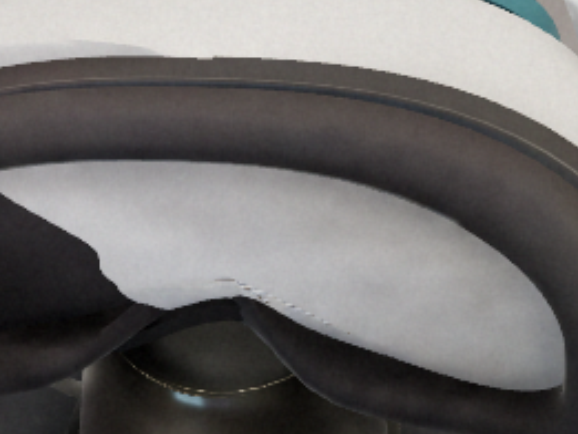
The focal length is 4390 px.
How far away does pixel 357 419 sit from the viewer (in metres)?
1.06

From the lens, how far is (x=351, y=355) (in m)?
1.01

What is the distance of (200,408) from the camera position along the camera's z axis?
1.03 meters

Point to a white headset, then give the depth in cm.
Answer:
(266,180), 97.8 cm

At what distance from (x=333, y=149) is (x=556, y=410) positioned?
79mm

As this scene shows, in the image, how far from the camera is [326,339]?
3.323ft

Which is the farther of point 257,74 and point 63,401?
point 63,401

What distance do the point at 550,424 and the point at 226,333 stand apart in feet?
0.32

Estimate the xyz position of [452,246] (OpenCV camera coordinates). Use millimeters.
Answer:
(36, 7, 966)

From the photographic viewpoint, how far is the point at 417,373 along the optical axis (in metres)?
1.00

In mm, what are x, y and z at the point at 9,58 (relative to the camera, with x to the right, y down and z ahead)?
(-62, -35, 974)

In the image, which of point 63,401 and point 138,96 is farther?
point 63,401

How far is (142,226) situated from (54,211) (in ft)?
0.07

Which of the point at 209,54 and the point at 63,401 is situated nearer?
the point at 209,54

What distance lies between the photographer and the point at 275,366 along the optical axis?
1.03 metres

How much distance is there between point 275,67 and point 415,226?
1.84 inches

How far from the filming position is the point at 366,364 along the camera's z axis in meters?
1.01

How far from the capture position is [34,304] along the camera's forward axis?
100.7cm
